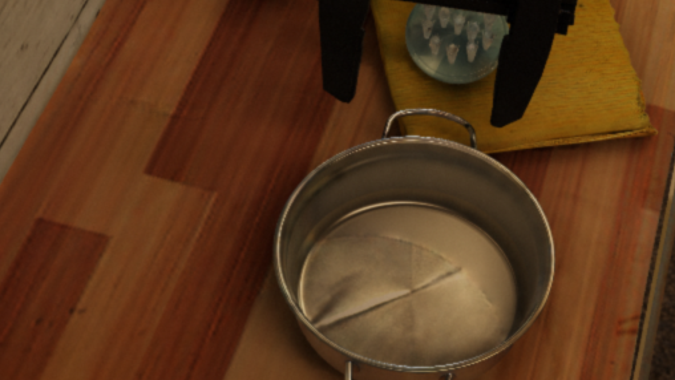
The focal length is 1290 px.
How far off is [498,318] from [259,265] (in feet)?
0.292

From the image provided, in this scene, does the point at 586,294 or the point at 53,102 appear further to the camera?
the point at 53,102

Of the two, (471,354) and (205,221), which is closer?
(471,354)

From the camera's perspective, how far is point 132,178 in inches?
19.52

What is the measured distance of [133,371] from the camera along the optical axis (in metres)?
0.446

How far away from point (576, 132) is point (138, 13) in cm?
18.7

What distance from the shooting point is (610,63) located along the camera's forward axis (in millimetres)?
521

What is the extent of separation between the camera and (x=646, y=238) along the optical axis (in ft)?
1.582

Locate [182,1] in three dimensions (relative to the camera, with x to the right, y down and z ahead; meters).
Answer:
(-0.064, -0.078, 0.552)

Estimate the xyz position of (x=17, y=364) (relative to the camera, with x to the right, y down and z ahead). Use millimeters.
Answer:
(-108, 60, 447)

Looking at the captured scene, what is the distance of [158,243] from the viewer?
1.568ft

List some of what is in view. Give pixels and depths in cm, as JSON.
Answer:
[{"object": "silver metal pot", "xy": [428, 234], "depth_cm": 48.1}]

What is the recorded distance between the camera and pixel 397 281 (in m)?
0.468

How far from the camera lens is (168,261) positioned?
1.553 ft

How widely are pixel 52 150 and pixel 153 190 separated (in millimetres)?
43

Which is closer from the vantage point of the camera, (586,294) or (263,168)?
(586,294)

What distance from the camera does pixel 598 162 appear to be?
50.4 centimetres
